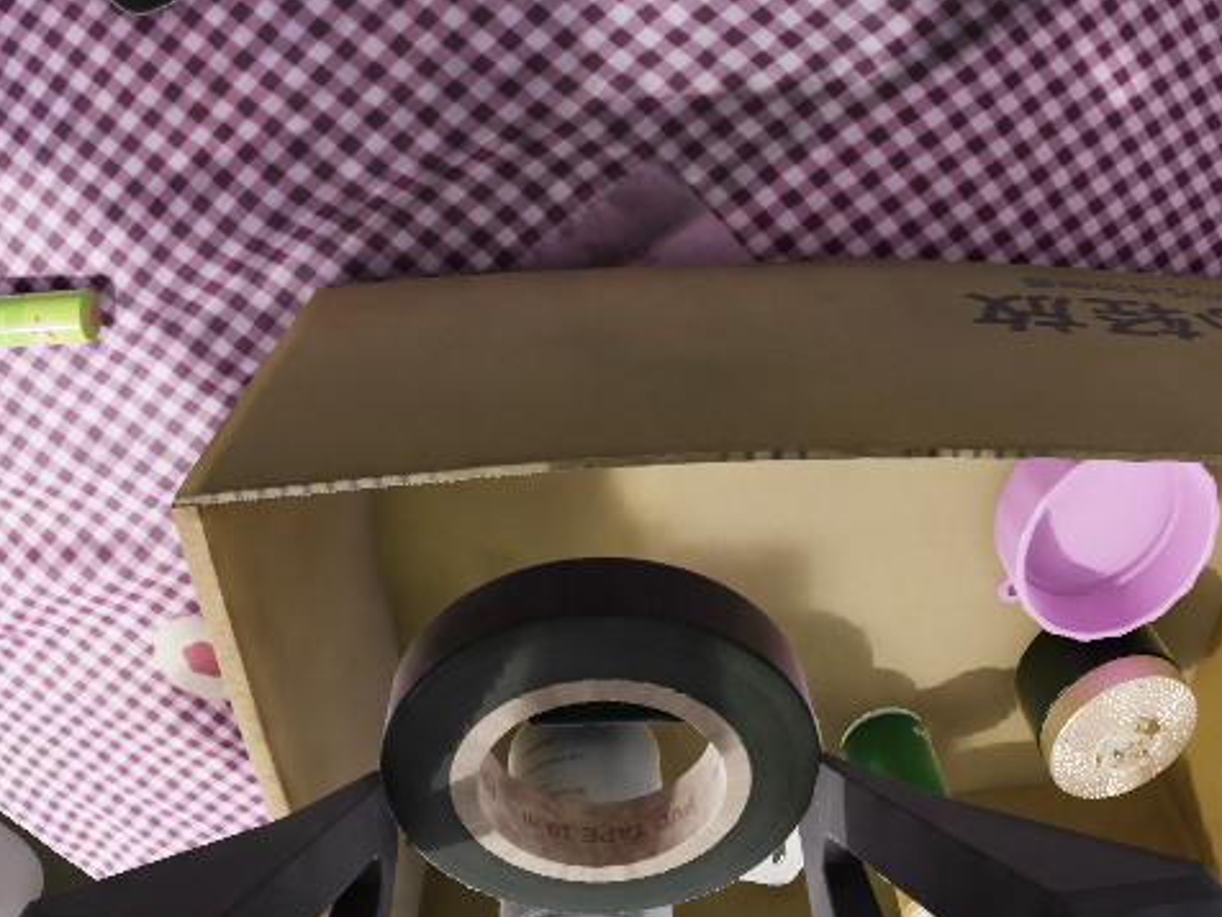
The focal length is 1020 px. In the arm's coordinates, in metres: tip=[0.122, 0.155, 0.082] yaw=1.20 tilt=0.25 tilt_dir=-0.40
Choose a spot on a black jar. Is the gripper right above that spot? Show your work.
Black jar: pixel (1056, 653)
Where the gripper would land: (587, 398)
Gap right in the image ≈ 0.150 m
Gap up in the image ≈ -0.078 m
Image right, in the arm's axes = (cos(yaw), sin(yaw)) = (cos(1.20), sin(1.20)) = (0.362, 0.932)
Image up, in the arm's axes = (-sin(yaw), cos(yaw)) = (-0.932, 0.362)
Move = gap right × image right + gap up × image up = 0.150 × (0.362, 0.932) + (-0.078) × (-0.932, 0.362) = (0.127, 0.112) m
Target = tip + move = (0.122, 0.155) + (0.127, 0.112) = (0.249, 0.267) m
Distance to move = √(0.127² + 0.112²) = 0.169 m
Lined up (within 0.02 m)? 0.169 ≥ 0.02, so no
